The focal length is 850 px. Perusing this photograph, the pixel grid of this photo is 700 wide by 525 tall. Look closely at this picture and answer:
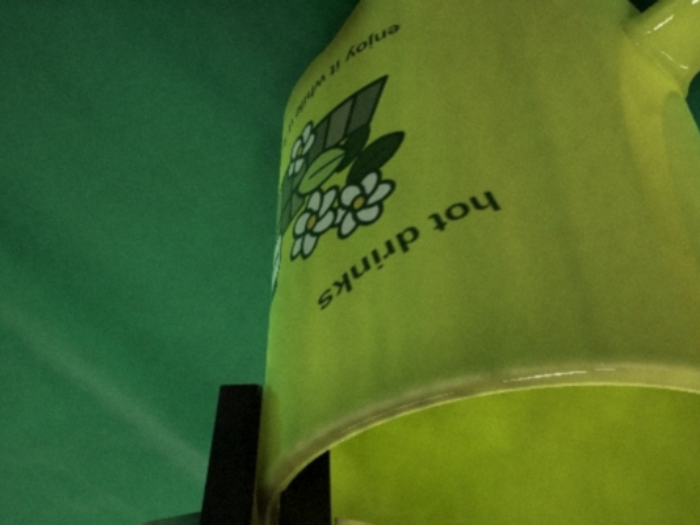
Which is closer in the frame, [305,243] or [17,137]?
[305,243]

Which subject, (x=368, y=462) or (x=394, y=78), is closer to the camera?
(x=394, y=78)

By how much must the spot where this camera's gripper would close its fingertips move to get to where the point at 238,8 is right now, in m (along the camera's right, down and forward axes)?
(-0.009, -0.076, 0.015)

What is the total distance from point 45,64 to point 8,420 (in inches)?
6.13

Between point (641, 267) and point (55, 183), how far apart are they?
14.5 centimetres

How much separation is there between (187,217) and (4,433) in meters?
0.13

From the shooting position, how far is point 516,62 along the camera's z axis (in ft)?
0.45

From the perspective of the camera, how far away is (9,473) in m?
0.32

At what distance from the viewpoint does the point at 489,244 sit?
112 mm

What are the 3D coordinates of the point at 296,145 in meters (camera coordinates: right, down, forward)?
(-0.010, -0.022, 0.158)

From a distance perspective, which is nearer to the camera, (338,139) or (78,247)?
(338,139)

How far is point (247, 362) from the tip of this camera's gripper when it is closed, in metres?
0.12

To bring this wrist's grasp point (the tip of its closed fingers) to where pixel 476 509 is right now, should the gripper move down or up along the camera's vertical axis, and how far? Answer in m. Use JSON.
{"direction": "down", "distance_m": 0.021}

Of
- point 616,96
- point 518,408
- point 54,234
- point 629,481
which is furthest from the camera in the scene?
point 54,234

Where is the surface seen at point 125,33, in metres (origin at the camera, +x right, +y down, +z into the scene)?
(-0.045, -0.046, 0.171)

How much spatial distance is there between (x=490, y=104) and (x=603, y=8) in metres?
0.04

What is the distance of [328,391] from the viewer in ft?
0.36

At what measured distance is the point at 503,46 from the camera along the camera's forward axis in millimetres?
140

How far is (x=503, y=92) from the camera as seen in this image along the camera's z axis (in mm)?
132

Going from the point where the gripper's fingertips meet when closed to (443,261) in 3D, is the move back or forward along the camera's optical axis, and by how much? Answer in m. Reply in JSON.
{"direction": "back", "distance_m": 0.031}

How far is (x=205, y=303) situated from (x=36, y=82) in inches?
3.26

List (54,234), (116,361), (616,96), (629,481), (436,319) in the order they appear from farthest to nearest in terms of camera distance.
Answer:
(116,361) → (54,234) → (629,481) → (616,96) → (436,319)

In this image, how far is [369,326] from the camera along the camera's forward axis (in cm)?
11.2

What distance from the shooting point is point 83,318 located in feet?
0.78

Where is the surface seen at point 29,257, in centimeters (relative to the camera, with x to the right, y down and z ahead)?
(-8.4, -0.1, 22.0)

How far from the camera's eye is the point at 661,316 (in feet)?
0.34
